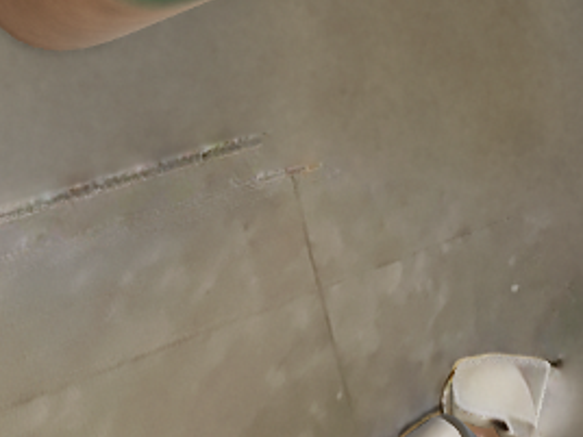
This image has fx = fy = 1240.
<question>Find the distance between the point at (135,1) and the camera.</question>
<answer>4.7 feet</answer>
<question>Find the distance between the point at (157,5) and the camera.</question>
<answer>4.7 feet</answer>
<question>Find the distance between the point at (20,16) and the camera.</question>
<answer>5.5 feet</answer>
